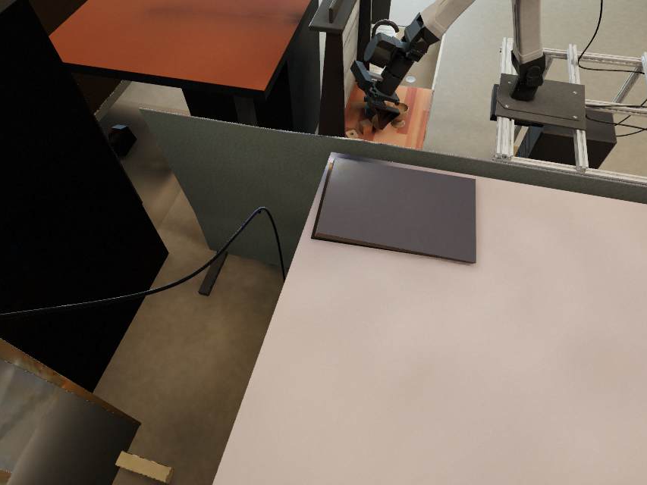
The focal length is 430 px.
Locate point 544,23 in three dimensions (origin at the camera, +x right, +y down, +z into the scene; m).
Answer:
(1.269, -1.262, 2.559)

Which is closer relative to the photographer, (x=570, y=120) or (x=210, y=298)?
(x=570, y=120)

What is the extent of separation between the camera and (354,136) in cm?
124.1

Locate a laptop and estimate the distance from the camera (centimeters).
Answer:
[450,206], 88.3 centimeters

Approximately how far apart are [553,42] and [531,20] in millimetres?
1706

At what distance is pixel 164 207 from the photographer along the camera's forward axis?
5.967 feet

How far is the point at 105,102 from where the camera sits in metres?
2.15

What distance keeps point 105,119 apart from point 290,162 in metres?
1.52

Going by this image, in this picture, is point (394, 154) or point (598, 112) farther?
point (598, 112)

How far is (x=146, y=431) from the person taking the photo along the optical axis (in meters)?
1.31

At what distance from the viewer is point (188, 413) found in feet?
4.40

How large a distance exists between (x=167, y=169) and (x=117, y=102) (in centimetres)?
61.2

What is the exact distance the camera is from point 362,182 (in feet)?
3.03

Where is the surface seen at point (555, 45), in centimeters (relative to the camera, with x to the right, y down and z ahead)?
(126.0, -107.3, 242.9)

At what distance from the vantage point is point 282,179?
1.19 m

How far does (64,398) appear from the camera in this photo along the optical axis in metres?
0.95

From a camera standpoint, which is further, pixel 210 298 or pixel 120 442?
pixel 210 298

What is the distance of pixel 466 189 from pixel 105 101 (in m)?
1.97
